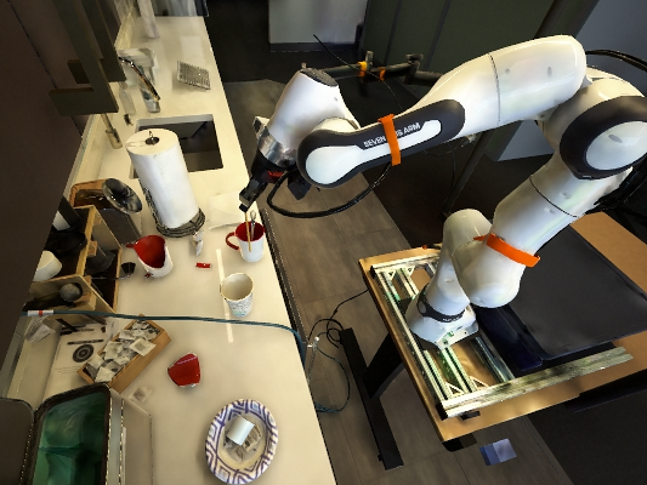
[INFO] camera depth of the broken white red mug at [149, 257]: 36in.
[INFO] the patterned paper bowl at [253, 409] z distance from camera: 27in.
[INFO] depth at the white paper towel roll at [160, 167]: 32in.
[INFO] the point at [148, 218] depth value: 42in.
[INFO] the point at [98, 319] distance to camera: 30in.
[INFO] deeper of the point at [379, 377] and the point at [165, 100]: The point at [165, 100].
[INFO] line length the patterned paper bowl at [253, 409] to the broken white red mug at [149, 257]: 22in.
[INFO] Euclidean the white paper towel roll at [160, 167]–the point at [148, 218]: 13in.
